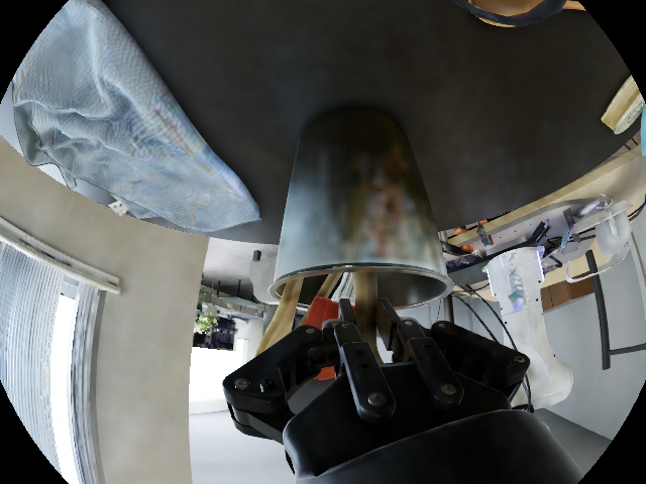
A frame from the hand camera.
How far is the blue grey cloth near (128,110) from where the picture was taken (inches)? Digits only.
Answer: 6.4
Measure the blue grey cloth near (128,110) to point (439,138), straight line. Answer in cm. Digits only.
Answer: 32.8
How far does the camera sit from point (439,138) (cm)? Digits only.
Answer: 22.4
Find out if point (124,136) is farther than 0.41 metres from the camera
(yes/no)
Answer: no
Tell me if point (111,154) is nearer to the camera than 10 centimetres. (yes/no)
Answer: no
